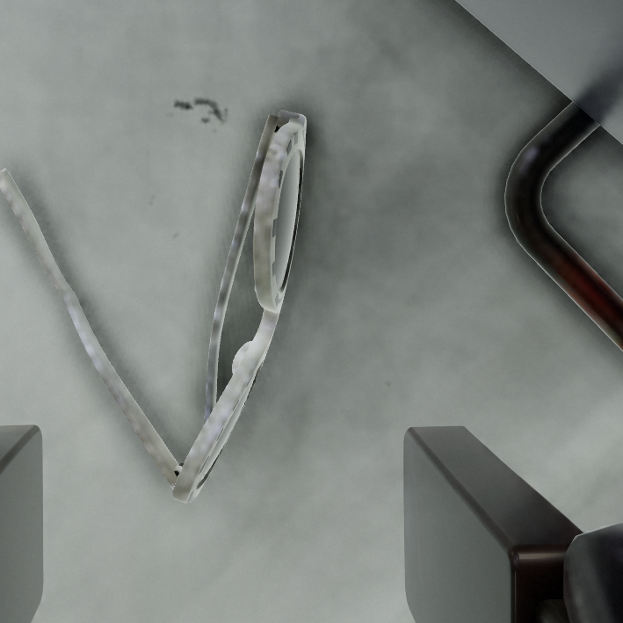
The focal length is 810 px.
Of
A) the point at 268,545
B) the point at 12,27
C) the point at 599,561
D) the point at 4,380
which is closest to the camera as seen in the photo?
the point at 599,561

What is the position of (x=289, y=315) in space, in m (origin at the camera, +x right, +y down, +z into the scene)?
(-0.008, 0.001, 0.270)

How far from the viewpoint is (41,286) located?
10.27 inches

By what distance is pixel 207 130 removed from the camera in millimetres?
247

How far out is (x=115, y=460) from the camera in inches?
11.20

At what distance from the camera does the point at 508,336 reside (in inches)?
10.94

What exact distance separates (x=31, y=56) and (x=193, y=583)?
193 millimetres

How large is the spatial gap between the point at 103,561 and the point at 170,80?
0.571 feet

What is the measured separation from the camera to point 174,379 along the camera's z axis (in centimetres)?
27.5

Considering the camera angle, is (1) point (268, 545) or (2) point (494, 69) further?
(1) point (268, 545)

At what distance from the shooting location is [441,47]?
24.4 cm

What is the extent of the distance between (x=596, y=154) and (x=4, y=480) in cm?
22.5

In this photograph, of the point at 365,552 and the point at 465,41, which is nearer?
the point at 465,41

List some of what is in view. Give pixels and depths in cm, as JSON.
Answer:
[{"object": "glasses", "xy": [282, 130], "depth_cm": 22.1}]

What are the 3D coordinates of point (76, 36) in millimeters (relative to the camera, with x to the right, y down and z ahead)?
(-71, -83, 234)

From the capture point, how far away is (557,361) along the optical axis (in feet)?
0.93

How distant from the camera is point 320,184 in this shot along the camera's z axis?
256 mm

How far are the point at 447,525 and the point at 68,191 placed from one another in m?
0.20
